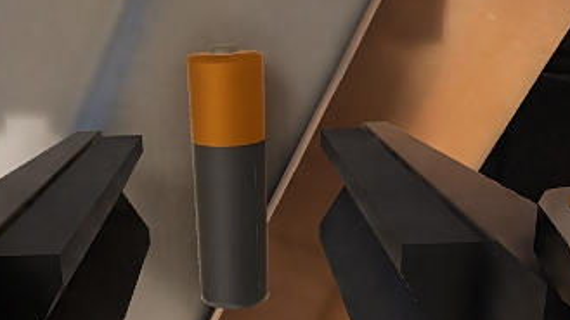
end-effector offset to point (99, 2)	1.0 inches to the left, 1.3 inches up and 0.6 inches forward
